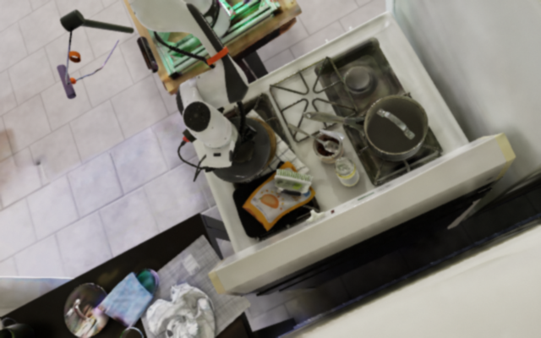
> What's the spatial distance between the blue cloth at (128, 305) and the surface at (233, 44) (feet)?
3.4
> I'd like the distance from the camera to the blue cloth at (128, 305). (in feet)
5.2
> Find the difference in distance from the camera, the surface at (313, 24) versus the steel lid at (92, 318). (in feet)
2.9
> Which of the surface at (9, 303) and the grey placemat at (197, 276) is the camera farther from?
surface at (9, 303)
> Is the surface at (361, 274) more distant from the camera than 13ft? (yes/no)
no
